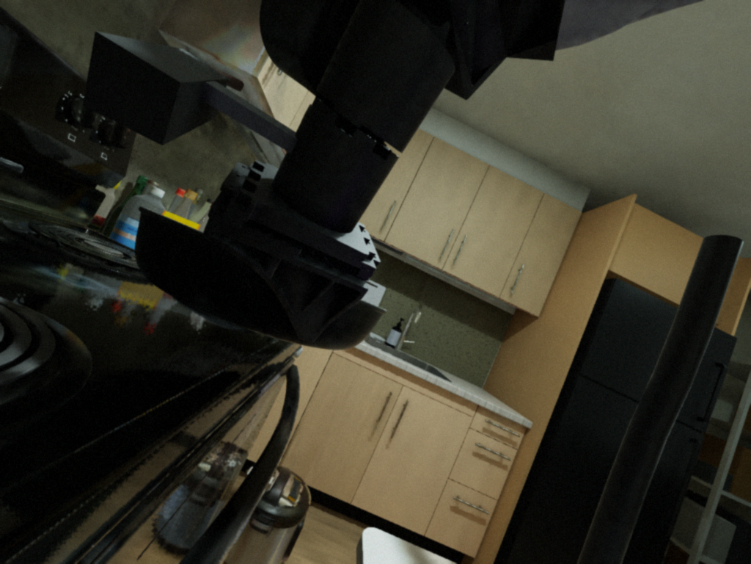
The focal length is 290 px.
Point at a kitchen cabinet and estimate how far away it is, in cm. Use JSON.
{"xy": [406, 480], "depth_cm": 150.2}
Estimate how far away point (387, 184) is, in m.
1.868
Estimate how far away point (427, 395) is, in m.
1.538
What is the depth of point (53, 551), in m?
0.112
